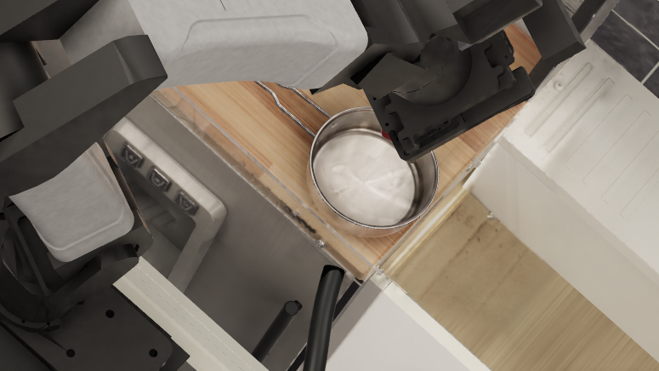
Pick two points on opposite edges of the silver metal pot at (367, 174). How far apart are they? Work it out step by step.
True size: about 7.7 cm
Opposite edges: (308, 190), (367, 106)
Size in pixels = sqrt((367 - 308)^2 + (190 - 106)^2) = 103 px
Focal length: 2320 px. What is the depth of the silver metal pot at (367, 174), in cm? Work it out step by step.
Depth = focal length * true size / size in pixels = 2320 * 7.7 / 103 = 173.4 cm
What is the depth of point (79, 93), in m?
1.20
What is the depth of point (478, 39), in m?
1.45
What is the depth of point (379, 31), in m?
1.36
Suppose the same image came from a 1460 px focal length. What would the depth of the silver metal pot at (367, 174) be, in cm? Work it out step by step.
Depth = focal length * true size / size in pixels = 1460 * 7.7 / 103 = 109.1 cm
